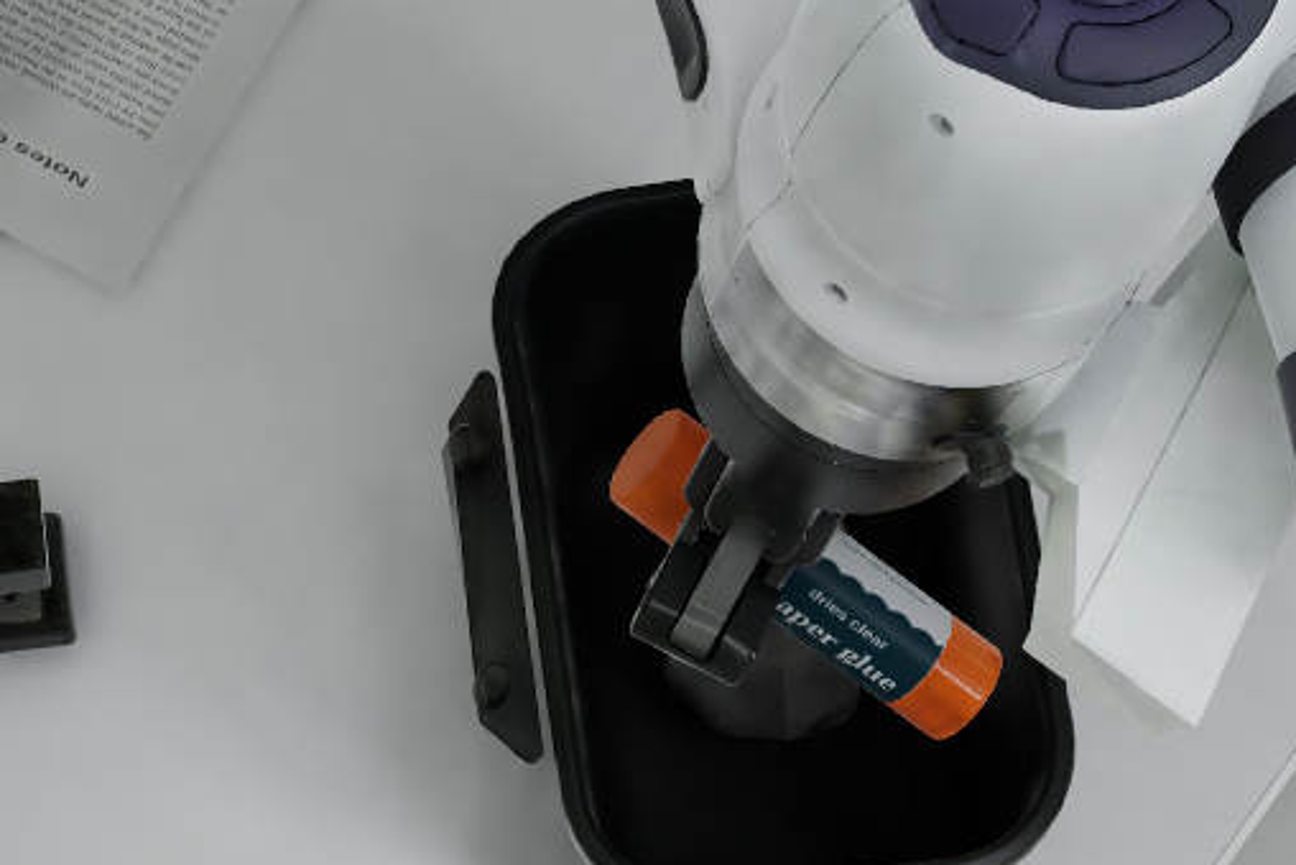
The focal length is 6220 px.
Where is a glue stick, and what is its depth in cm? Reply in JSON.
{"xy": [919, 677], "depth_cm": 149.1}
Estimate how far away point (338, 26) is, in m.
1.763
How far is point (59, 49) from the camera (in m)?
1.757
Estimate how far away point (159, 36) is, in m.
1.759
